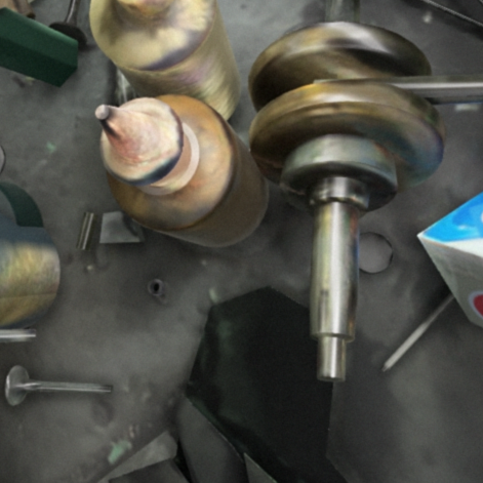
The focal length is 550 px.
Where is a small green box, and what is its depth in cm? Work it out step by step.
Location: (32, 50)
Edge pixels: (10, 69), (31, 19)
Size in pixels = √((31 − 10)² + (69 − 19)²) = 54 px
True size ≈ 3.0 cm
Distance = focal length × true size / size in pixels = 550 × 3.0 / 54 = 30.6 cm
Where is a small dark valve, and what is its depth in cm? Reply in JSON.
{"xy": [65, 26], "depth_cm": 32.2}
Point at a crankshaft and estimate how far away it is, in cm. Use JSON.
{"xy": [353, 148], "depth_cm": 23.1}
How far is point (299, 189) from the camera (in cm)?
25.3
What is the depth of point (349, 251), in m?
0.231
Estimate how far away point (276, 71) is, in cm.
24.9
